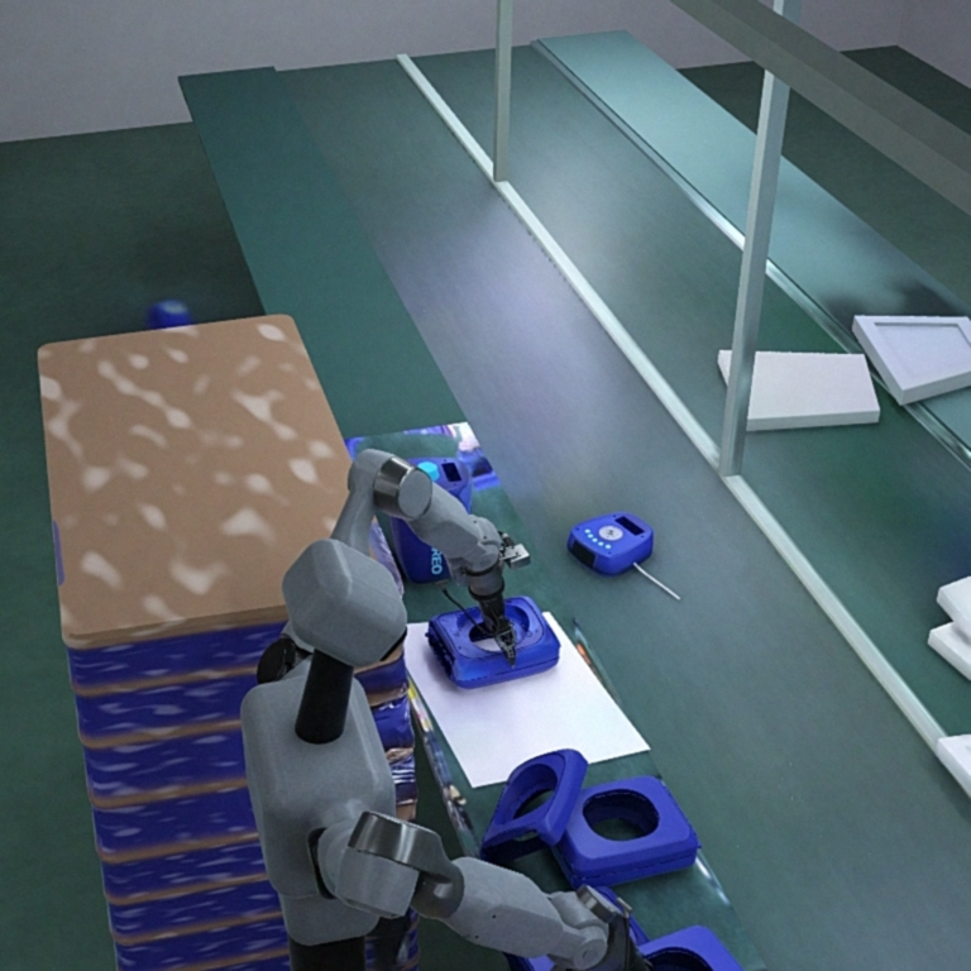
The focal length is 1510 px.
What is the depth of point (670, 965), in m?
2.371
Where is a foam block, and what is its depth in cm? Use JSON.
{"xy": [923, 358], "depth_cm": 391.9}
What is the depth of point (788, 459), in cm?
365.6
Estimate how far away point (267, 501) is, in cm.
294.5
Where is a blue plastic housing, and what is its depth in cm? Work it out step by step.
Position in the image: (666, 845)
Edge pixels: (610, 782), (634, 879)
Size in pixels = sqrt((634 - 610)^2 + (879 - 782)^2) = 100 px
True size ≈ 17.6 cm
Distance = focal length * true size / size in pixels = 1510 * 17.6 / 100 = 265.8 cm
